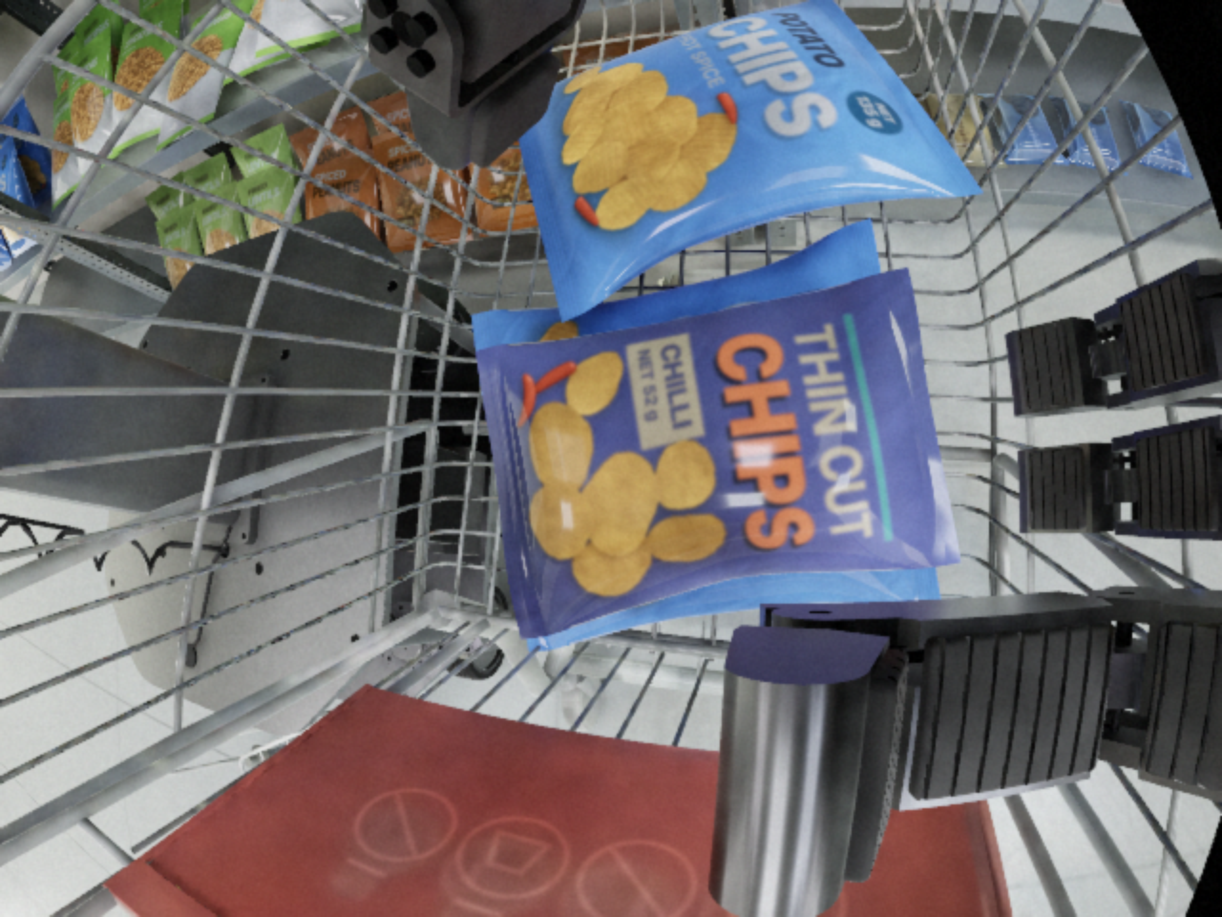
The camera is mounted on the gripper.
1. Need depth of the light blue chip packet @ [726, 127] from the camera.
0.279 metres.
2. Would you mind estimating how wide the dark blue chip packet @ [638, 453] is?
0.111 metres.
